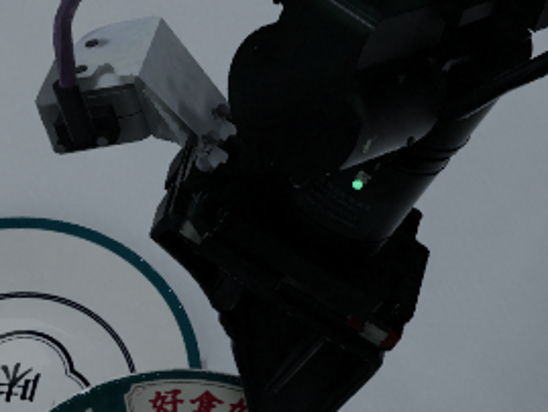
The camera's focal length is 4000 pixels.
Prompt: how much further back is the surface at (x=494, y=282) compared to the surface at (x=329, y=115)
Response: about 1.4ft

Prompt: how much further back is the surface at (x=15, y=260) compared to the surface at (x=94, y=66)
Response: about 1.1ft

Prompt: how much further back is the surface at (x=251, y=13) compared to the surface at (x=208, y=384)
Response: about 1.2ft

